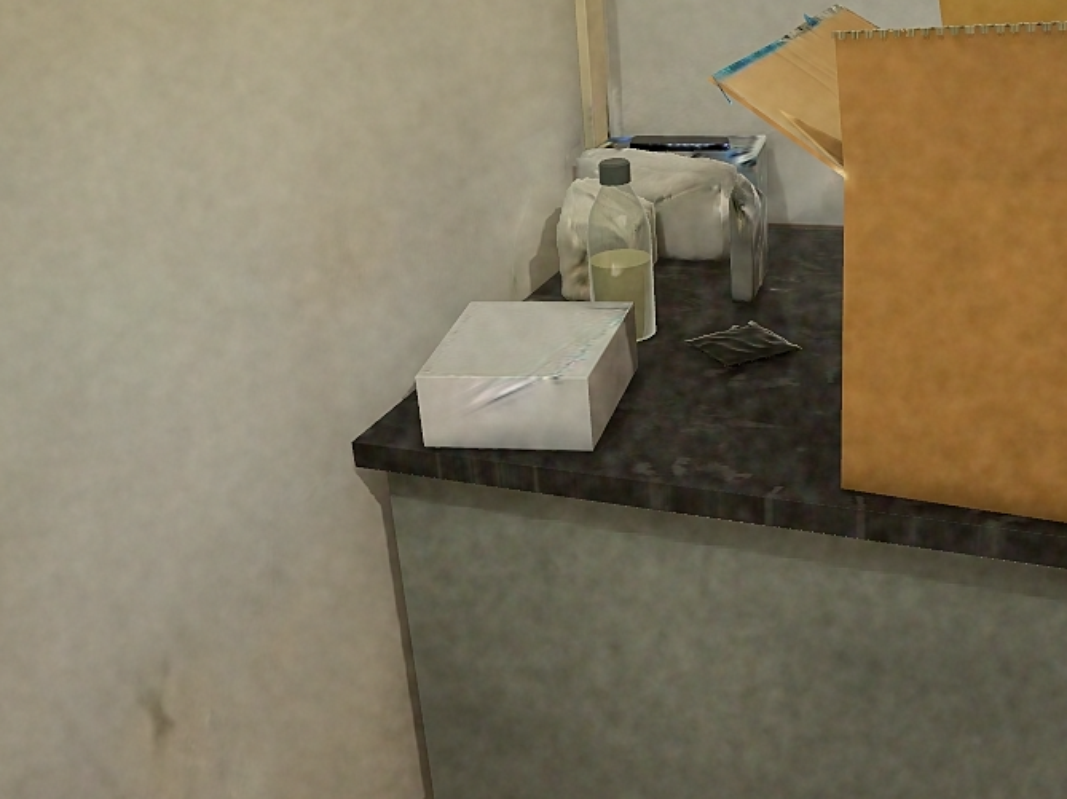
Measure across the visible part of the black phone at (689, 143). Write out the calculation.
Real size: about 11.8 cm
Opposite edges: (630, 143), (730, 143)
Size in pixels = 730 - 630 = 100 px
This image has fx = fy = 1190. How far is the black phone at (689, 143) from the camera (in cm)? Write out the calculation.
Distance from the camera = focal length * real size / size in pixels = 1190 * 11.8 / 100 = 140.4 cm
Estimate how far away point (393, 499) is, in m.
1.041
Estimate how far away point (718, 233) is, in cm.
133.9
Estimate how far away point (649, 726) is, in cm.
101.2
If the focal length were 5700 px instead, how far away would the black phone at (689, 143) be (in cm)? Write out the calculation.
Distance from the camera = focal length * real size / size in pixels = 5700 * 11.8 / 100 = 672.6 cm
